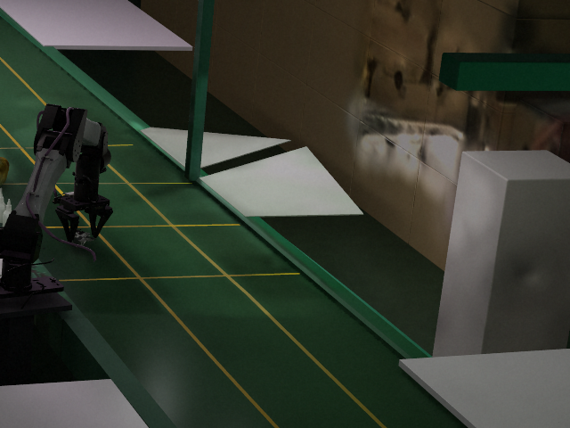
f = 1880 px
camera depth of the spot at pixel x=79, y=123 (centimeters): 414
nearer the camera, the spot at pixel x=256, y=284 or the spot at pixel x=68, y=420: spot at pixel x=68, y=420
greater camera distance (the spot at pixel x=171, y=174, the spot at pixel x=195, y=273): spot at pixel x=171, y=174
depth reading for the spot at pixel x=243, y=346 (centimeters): 400
